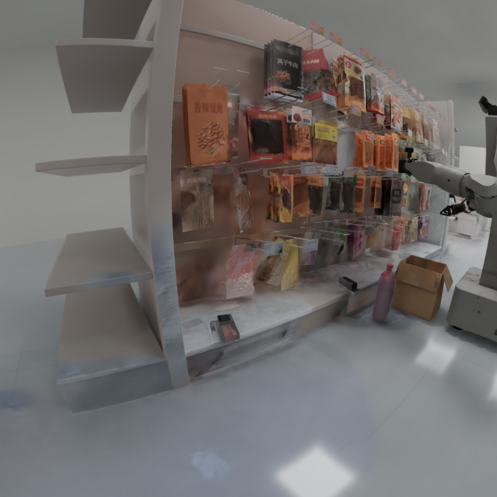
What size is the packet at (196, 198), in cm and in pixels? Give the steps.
Physical size ≈ 21.4 cm
Endpoints: (195, 169), (198, 228)
Size in the image = √((198 - 195)² + (228 - 169)²) = 59 px
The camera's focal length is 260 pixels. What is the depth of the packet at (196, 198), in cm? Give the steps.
Depth = focal length · physical size / size in the image = 260 · 21.4 / 59 = 94.3 cm
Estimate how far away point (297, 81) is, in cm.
103.5
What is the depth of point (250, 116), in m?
1.00
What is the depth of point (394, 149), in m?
1.43
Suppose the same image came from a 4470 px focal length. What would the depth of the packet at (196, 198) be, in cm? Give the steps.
Depth = focal length · physical size / size in the image = 4470 · 21.4 / 59 = 1621.3 cm
